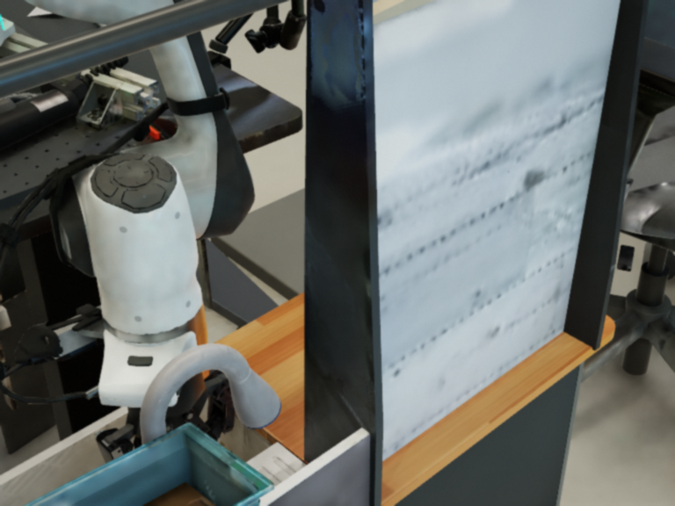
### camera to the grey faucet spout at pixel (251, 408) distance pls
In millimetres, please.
846 mm.

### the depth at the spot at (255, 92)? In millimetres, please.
1318 mm.

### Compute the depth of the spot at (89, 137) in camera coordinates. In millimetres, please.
1198 mm.

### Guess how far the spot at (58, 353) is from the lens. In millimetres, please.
934 mm.

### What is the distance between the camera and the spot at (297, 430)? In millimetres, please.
1030 mm.

